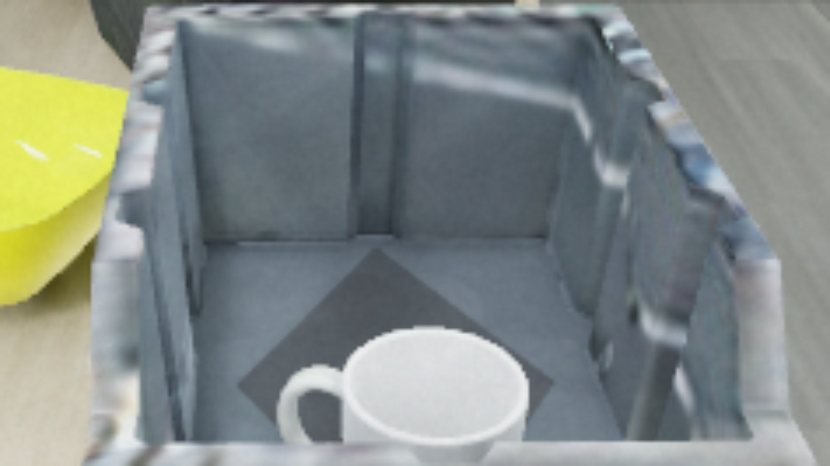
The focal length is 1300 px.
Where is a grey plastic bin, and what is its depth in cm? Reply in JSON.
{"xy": [583, 194], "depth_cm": 75.4}
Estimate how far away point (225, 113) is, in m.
0.780
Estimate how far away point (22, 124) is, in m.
0.902
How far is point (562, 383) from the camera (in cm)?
70.3
